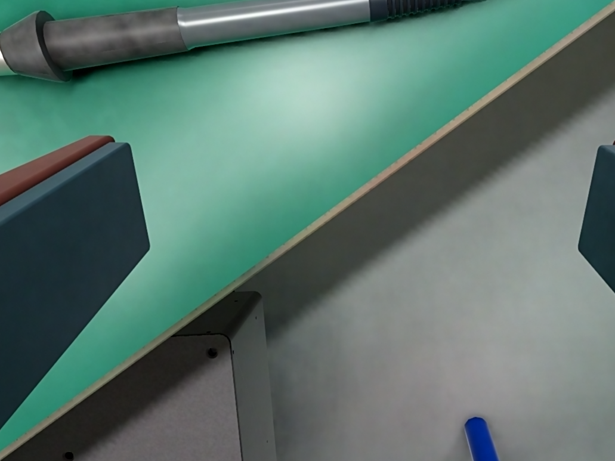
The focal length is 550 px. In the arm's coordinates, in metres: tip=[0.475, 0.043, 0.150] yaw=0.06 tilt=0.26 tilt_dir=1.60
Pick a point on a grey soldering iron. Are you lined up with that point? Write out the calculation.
Grey soldering iron: at (64, 52)
Going straight down, the gripper lands at: (361, 170)
Error right in the picture ≈ -0.092 m
Error up in the picture ≈ 0.037 m
Picture right, in the arm's axes = (cos(yaw), sin(yaw)) = (cos(0.06), sin(0.06)) = (0.998, 0.060)
Picture up, in the arm's axes = (-sin(yaw), cos(yaw)) = (-0.060, 0.998)
Move = error right × picture right + error up × picture up = -0.092 × (0.998, 0.060) + 0.037 × (-0.060, 0.998) = (-0.094, 0.031) m
Goal = tip + move = (0.475, 0.043) + (-0.094, 0.031) = (0.381, 0.074) m
Distance to move = √((-0.094)² + 0.031²) = 0.099 m
Lined up (within 0.02 m)? 0.099 ≥ 0.02, so no
